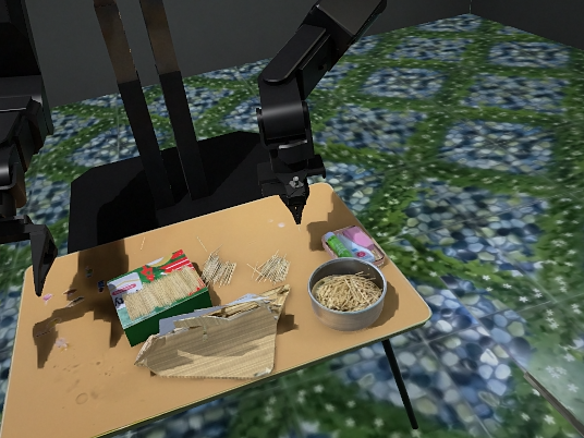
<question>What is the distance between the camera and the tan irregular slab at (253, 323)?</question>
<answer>About 29.4 inches</answer>
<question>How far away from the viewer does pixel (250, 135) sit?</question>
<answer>About 62.1 inches</answer>
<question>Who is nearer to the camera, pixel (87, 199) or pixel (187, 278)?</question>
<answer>Pixel (187, 278)</answer>
